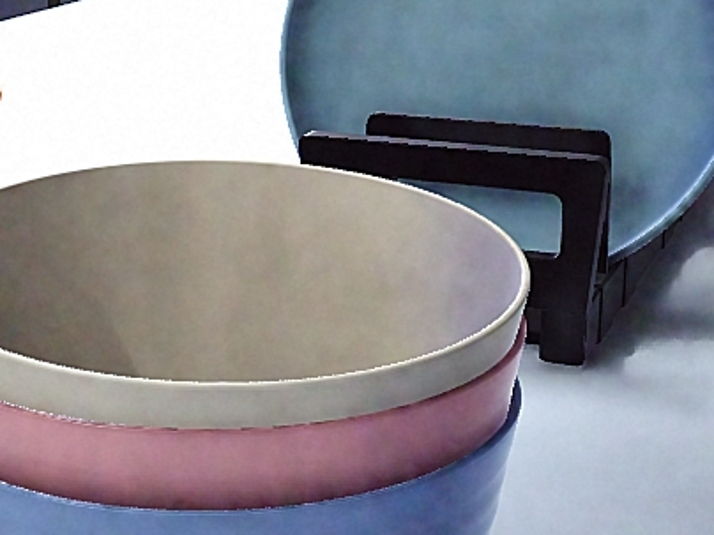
camera to pixel column 631, row 368 distance pls
[1] 123.6 cm
[2] 265.6 cm
[3] 570.8 cm
[4] 57.5 cm
4

Depth to pixel column 57, row 415, please.
[1] 7.4 cm
[2] 14.7 cm
[3] 3.7 cm
[4] 29.3 cm
4

How far off is pixel column 92, row 103 from pixel column 83, row 52?
[1] 82.9 cm
[2] 21.4 cm
[3] 42.1 cm
2

In this picture, how far from the camera is pixel column 398, row 433?
[1] 30.3 cm
[2] 54.4 cm
1

For pixel column 354, row 23 and pixel column 532, row 479, how much farther from the camera is the first?
[1] 34.4 cm
[2] 63.2 cm
[3] 18.7 cm
3

